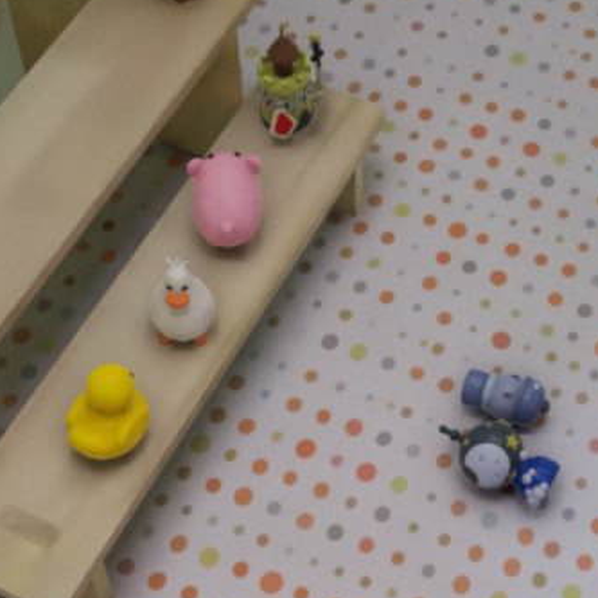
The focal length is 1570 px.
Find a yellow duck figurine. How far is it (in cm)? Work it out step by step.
Location: (96, 426)
Edge pixels: (87, 456), (132, 375)
Size in pixels = √((132 − 87)² + (456 − 375)²) = 93 px
Physical size ≈ 3.7 cm
Distance from the camera = focal length × physical size ÷ size in pixels = 1570 × 3.7 ÷ 93 = 62.5 cm
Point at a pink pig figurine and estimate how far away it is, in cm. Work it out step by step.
Location: (227, 185)
Edge pixels: (224, 152), (224, 245)
Size in pixels = 245 − 152 = 93 px
Physical size ≈ 4.3 cm
Distance from the camera = focal length × physical size ÷ size in pixels = 1570 × 4.3 ÷ 93 = 72.6 cm
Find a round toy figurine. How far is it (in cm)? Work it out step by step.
Location: (503, 458)
Edge pixels: (474, 484), (517, 432)
Size in pixels = √((517 − 474)² + (484 − 432)²) = 67 px
Physical size ≈ 3.0 cm
Distance from the camera = focal length × physical size ÷ size in pixels = 1570 × 3.0 ÷ 67 = 70.3 cm
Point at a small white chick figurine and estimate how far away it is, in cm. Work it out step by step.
Location: (184, 306)
Edge pixels: (151, 302), (213, 302)
Size in pixels = 213 − 151 = 62 px
Physical size ≈ 2.7 cm
Distance from the camera = focal length × physical size ÷ size in pixels = 1570 × 2.7 ÷ 62 = 68.4 cm
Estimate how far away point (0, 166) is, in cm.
68.1
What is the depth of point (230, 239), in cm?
71.3
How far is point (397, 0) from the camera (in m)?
0.901
